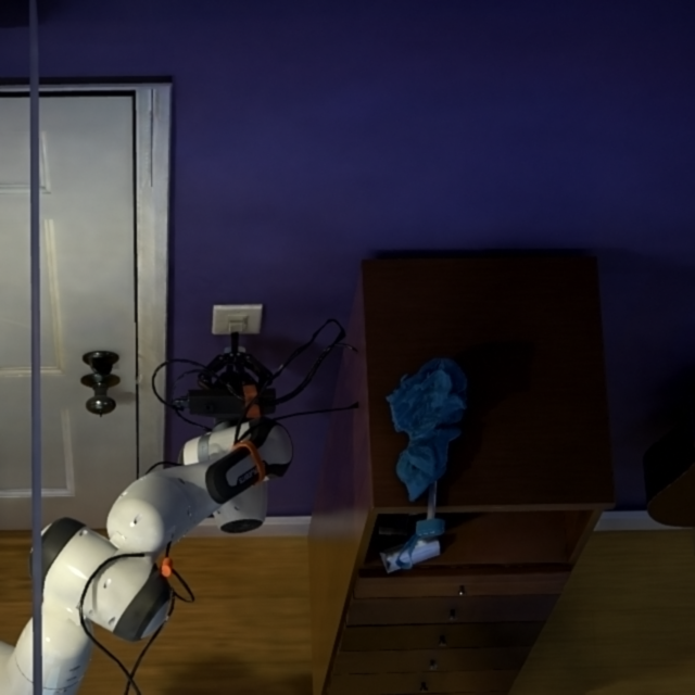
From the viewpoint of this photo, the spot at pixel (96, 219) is 4.10 metres away.
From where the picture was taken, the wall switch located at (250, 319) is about 4.49 metres away.
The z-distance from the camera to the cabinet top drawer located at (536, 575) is 4.48 metres.
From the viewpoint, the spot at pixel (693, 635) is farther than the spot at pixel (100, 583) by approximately 1.66 metres.
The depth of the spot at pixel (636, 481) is 5.45 metres.
